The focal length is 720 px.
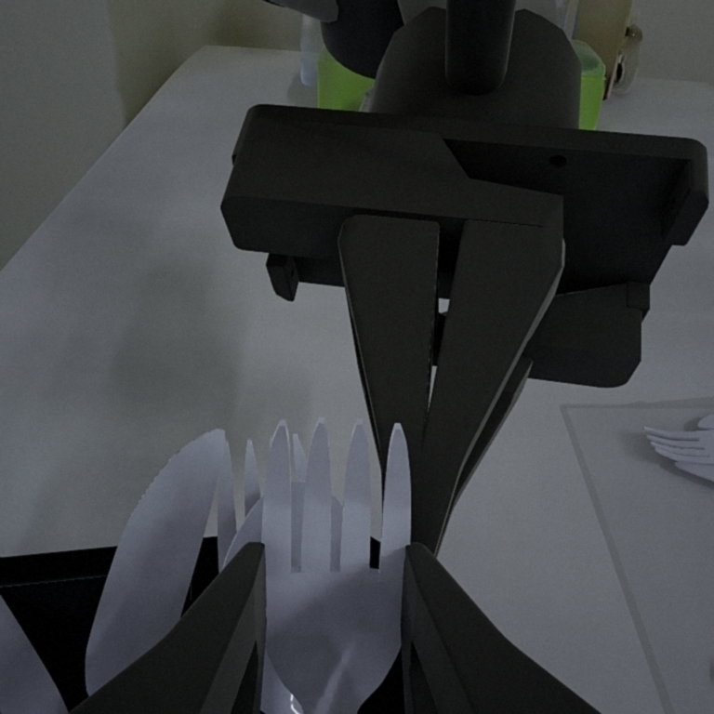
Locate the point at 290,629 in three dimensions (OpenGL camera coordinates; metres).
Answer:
(-0.011, -0.044, -0.117)

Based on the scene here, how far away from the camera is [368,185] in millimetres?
151

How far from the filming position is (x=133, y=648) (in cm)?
16.2

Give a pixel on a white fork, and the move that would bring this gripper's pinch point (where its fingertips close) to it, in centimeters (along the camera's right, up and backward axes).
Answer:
[348, 658], offset (0.2, -1.5, -0.3)

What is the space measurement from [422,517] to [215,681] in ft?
0.23

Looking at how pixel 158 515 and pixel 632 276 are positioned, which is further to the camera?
pixel 632 276

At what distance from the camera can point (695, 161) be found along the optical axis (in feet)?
0.48

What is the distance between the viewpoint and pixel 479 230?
140mm

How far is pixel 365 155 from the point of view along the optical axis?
0.505ft

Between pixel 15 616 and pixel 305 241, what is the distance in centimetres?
10.7

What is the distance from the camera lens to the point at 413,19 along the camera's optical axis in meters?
0.19

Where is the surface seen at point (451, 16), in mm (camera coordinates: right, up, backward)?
(19, 68, -145)

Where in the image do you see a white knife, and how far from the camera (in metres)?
(167, 568), 0.158 metres

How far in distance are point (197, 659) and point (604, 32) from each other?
909 mm

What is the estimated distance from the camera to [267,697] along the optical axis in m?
0.15

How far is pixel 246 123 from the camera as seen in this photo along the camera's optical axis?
161 millimetres

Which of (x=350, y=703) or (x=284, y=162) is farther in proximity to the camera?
(x=284, y=162)

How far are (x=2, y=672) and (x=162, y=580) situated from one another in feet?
0.12

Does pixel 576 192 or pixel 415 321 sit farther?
pixel 576 192
